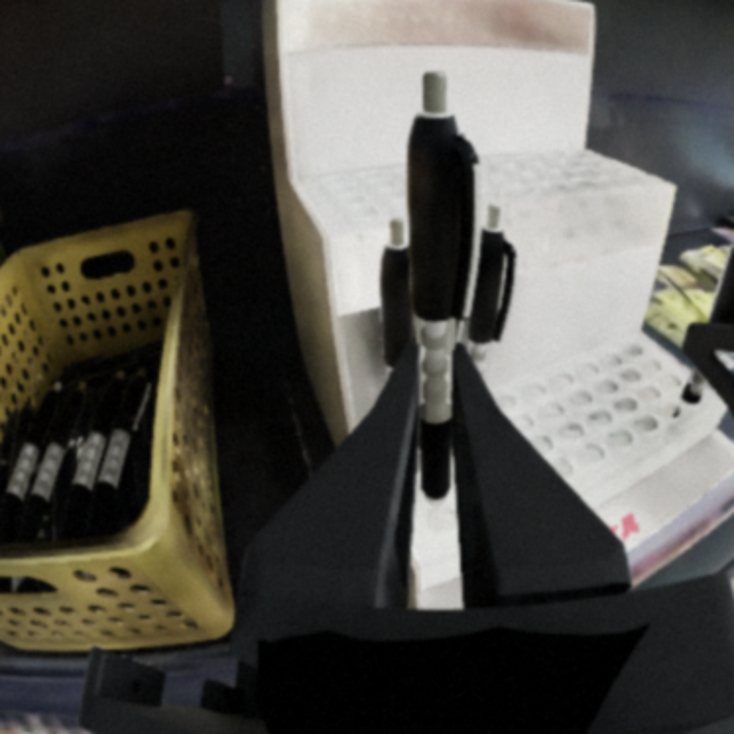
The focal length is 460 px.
Depth estimate for the black pen at (431, 223), please. Reply in plain English.
In this image, the depth of the black pen at (431, 223) is roughly 91 mm.
What's the z-distance of the spot at (498, 520) from the camera? Reply in plain English.
The image puts the spot at (498, 520) at a depth of 64 mm.
Is the plastic basket at (166, 571) at less than 70 mm from the camera?
No.
What's the depth of the spot at (201, 93) in this frame? Reply in plain English.
By my estimate, the spot at (201, 93) is 306 mm from the camera.
If you stretched a string from the black pen at (431, 223) straight to the plastic basket at (166, 571), how long would it be? Reply in plain English.
distance from the black pen at (431, 223) to the plastic basket at (166, 571) is roughly 142 mm
Could you check if the spot at (520, 305) is closer to the camera than 100 mm?
No.
